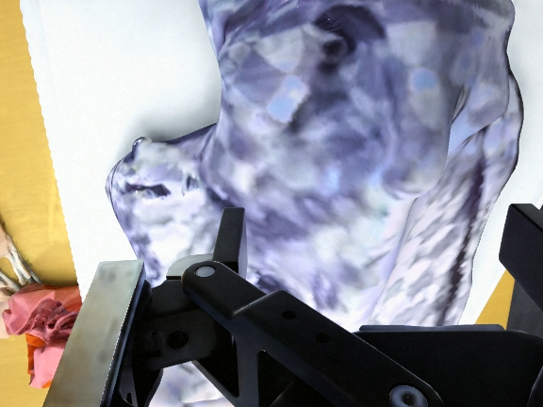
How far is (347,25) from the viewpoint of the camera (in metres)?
0.15

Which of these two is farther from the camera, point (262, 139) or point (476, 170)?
point (476, 170)

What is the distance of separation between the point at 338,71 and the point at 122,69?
11.1 centimetres

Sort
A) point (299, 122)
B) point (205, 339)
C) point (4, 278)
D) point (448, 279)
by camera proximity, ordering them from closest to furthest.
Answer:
point (205, 339) → point (299, 122) → point (448, 279) → point (4, 278)

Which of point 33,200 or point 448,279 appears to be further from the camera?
point 33,200

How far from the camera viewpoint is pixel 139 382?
0.11m

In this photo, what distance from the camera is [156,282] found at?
0.23 metres

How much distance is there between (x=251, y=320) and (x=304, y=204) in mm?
103

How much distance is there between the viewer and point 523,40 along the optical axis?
0.696 ft

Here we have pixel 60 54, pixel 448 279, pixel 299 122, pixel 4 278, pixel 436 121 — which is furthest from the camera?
pixel 4 278

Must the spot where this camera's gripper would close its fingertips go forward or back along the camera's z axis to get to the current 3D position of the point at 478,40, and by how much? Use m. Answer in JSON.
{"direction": "back", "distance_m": 0.024}

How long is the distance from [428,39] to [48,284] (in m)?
0.52

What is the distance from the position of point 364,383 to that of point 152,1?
184 mm

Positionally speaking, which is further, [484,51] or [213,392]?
[213,392]

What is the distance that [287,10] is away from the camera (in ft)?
0.50

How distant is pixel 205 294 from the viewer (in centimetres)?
10.6

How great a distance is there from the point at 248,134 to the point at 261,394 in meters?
0.10

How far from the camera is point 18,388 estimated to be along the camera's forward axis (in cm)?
66.5

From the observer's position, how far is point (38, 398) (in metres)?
0.68

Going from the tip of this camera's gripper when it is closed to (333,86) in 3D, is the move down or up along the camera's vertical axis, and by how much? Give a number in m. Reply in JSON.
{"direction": "up", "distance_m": 0.045}

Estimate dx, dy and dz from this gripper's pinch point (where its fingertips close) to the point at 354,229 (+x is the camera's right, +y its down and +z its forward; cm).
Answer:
(-0.2, 0.6, 1.1)

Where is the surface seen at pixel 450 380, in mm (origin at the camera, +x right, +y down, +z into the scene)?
(32, 32, 85)

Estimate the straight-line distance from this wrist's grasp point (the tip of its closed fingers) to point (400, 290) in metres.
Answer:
0.12

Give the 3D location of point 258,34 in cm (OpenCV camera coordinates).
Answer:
(-0.4, -5.7, 15.9)

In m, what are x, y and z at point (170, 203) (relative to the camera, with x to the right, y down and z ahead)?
(-0.047, 0.000, 0.217)

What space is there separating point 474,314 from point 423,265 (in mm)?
88

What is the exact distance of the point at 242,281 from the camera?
0.11 m
